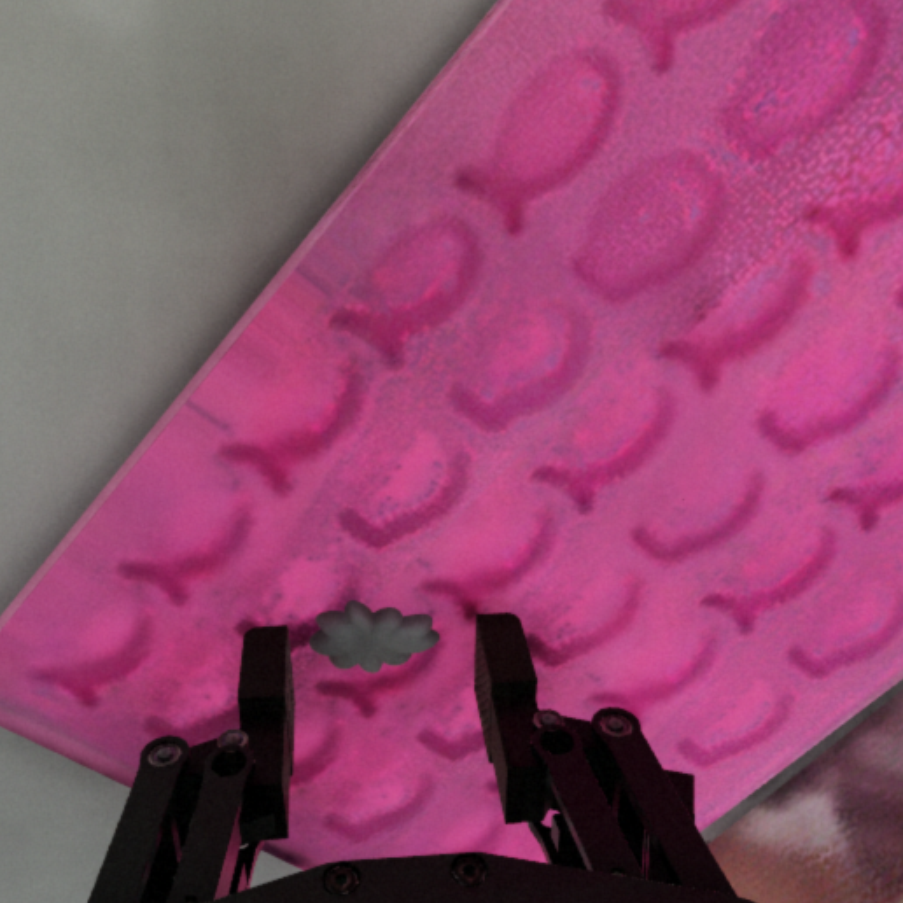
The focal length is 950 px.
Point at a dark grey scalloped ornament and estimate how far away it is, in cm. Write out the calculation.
Location: (364, 629)
Edges: (320, 629), (428, 649)
Size in the image = √((428 − 320)² + (649 − 629)²) = 110 px
Physical size ≈ 2.1 cm
Distance from the camera = focal length × physical size ÷ size in the image = 950 × 2.1 ÷ 110 = 18.1 cm
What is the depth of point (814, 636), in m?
0.186
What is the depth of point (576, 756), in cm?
14.1
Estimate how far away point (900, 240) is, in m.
0.150
